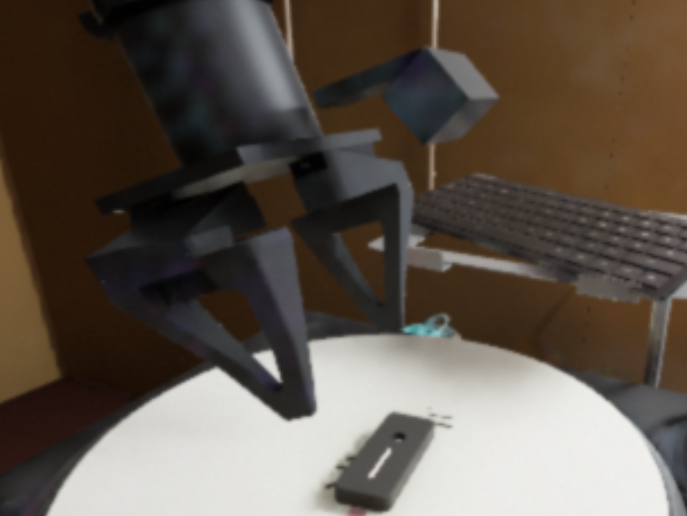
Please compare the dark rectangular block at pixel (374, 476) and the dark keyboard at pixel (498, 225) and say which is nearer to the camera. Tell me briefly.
The nearer one is the dark rectangular block.
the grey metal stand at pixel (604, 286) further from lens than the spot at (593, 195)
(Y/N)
N
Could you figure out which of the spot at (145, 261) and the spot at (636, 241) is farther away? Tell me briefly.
Probably the spot at (636, 241).
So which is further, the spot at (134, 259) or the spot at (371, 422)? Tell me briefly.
The more distant is the spot at (371, 422).
